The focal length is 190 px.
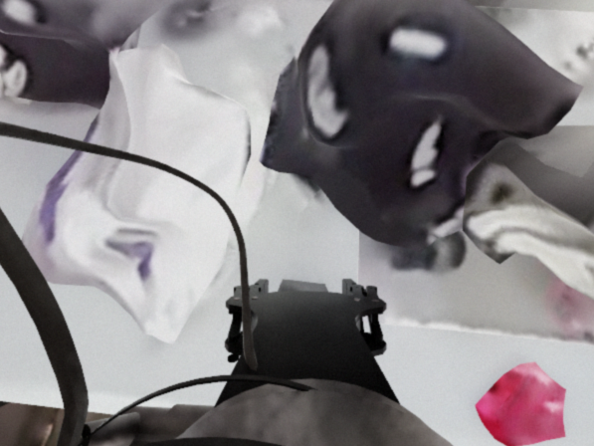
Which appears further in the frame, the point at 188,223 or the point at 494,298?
the point at 494,298

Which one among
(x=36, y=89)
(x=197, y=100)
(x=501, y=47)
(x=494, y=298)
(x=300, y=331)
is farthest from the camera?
(x=36, y=89)

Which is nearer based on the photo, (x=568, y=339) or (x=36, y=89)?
(x=568, y=339)

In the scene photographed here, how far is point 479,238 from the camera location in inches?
5.54

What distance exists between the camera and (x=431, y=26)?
0.342ft

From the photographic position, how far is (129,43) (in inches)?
8.62

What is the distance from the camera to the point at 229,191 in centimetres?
15.7

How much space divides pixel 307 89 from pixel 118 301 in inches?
9.64

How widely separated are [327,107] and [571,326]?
1.020 feet

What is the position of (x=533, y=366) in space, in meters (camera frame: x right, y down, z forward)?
(0.216, 0.132, 0.160)

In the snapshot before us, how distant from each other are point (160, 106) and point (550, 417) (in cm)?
41.4

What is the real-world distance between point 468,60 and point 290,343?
169 millimetres

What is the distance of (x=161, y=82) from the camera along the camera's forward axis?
14.5 centimetres

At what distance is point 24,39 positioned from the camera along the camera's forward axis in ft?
0.749

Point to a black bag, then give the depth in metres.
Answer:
[377, 134], 0.164 metres

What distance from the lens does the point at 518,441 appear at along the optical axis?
151mm

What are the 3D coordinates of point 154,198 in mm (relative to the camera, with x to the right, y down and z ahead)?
(-107, -18, 149)

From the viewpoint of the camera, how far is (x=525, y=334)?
17.3cm
